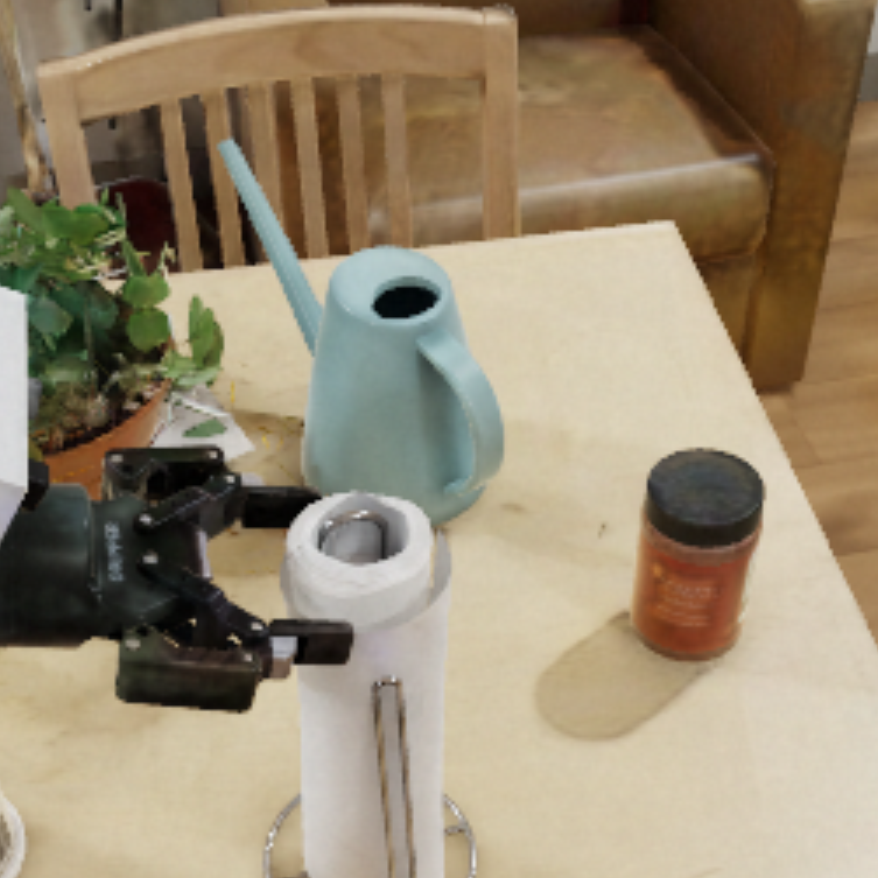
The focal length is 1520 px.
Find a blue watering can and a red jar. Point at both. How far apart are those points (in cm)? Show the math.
Blue watering can: at (393, 379), depth ≈ 103.3 cm
Red jar: at (694, 599), depth ≈ 95.5 cm
Gap in the image plane ≈ 23.7 cm
Depth gap = 103.3 − 95.5 = 7.8 cm
Total distance = √(gap in the image plane² + depth gap²) = √(23.7² + 7.8²) = 25.0 cm
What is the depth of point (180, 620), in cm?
66.9
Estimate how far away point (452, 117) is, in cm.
214.2
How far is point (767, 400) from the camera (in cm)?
232.1
